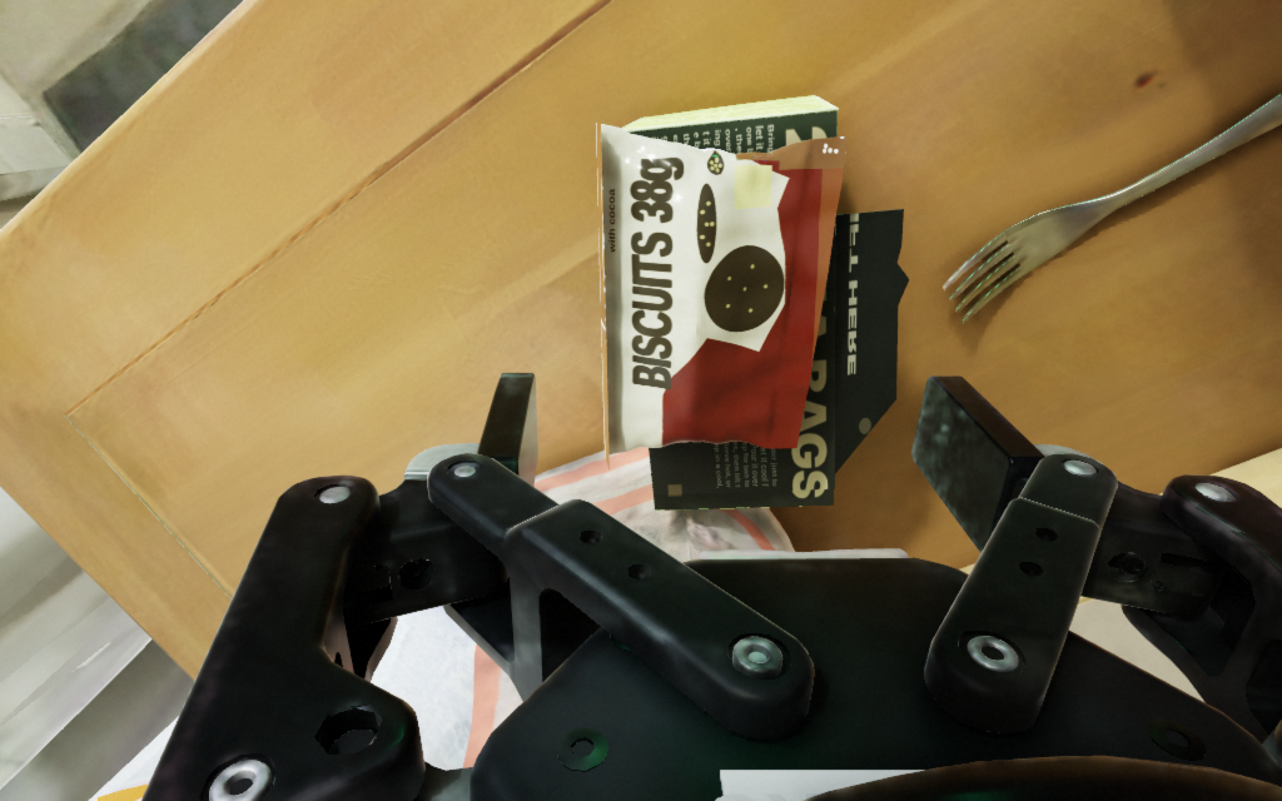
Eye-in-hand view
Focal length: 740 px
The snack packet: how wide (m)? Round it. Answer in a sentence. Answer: The width of the snack packet is 0.07 meters.
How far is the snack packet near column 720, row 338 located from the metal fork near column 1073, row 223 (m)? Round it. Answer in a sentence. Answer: The distance separating the snack packet near column 720, row 338 and the metal fork near column 1073, row 223 is roughly 0.17 meters.
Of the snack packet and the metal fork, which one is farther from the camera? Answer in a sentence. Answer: Looking at the metal fork and the snack packet, the one further back is the metal fork.
